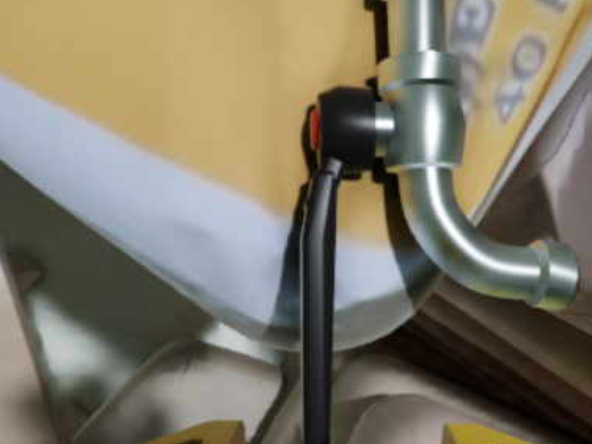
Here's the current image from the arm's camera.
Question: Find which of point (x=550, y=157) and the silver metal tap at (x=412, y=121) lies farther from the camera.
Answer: The farther one is point (x=550, y=157).

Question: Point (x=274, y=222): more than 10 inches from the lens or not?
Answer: no

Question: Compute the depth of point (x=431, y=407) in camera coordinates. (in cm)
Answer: Around 37.6 centimeters.

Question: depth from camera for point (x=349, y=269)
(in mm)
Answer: Looks like 143 millimeters.

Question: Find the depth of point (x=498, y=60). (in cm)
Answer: The depth is 15.1 centimeters.

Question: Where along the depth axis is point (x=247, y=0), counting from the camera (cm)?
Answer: Roughly 13.9 centimeters.

